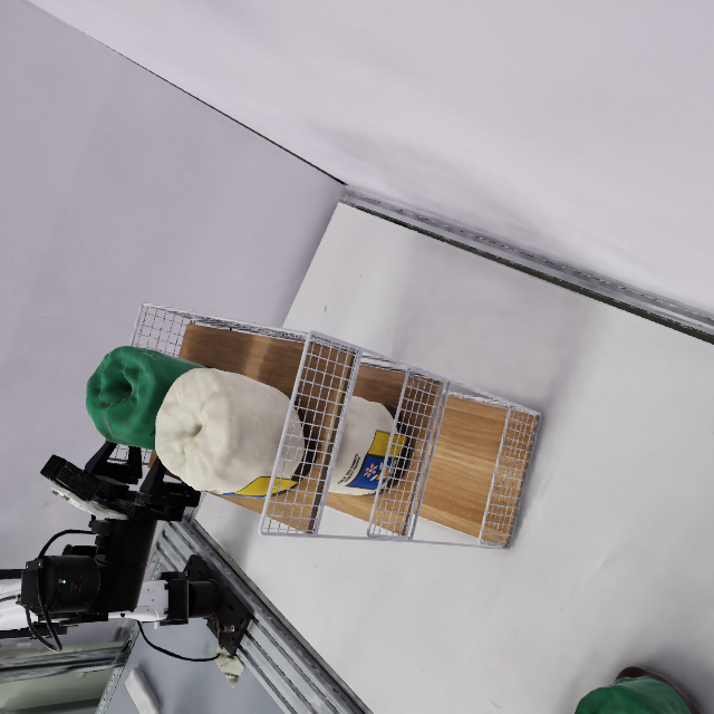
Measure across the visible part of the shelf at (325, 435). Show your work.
Actual span ≈ 19.9 cm
Edge pixels: (309, 537), (342, 340)
Apparent span = √((342 − 309)² + (537 − 340)²) = 200 px
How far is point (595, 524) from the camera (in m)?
0.955
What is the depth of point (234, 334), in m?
0.867
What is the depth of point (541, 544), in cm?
99.8
